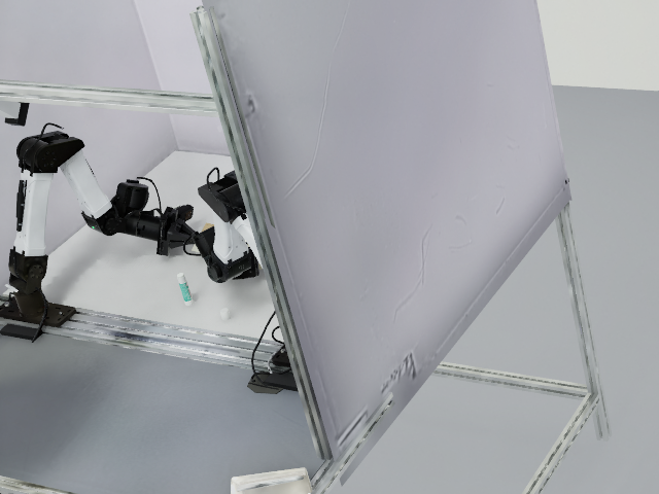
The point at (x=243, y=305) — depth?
3.92 m
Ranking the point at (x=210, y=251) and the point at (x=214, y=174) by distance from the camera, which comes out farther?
The point at (x=214, y=174)
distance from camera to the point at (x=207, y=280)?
4.05 m
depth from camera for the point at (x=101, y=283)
4.15 m
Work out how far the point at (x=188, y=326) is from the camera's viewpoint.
3.89 m
